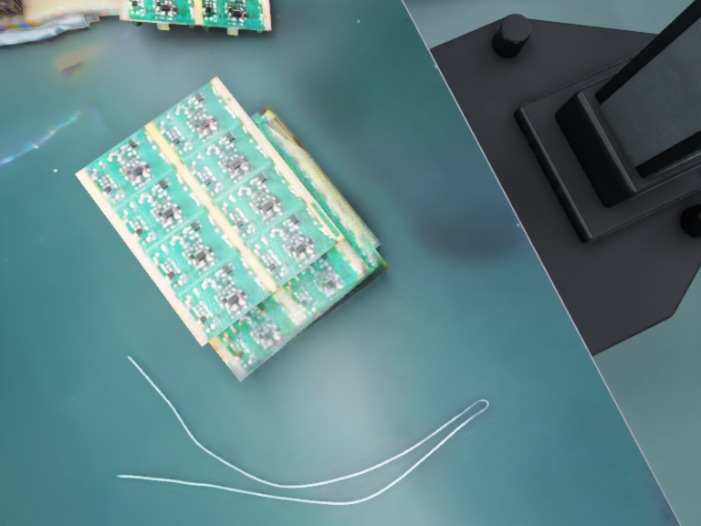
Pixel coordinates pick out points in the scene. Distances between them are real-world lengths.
Find the distance between the spot at pixel column 550, row 210 and the spot at pixel column 535, row 130.
Answer: approximately 5.2 in
Give the depth of the spot at pixel column 413, row 122 relative to the camera.
Answer: approximately 13.6 in
Range to the spot at pixel column 118, row 378?
Answer: approximately 12.4 in
Camera distance of the spot at pixel column 550, row 210?
Answer: approximately 31.7 in
How much distance separates the camera from the spot at pixel column 290, row 267?
Answer: approximately 10.6 in
Check whether the distance from the camera to the spot at pixel column 535, row 130 is below 20 in. Return a boolean.
Answer: false
How far into the scene is the spot at pixel column 176, row 452, counting from the camera?
Answer: approximately 12.1 in
Estimate how far from the lens the spot at pixel column 56, row 257 is.
Answer: approximately 12.8 in
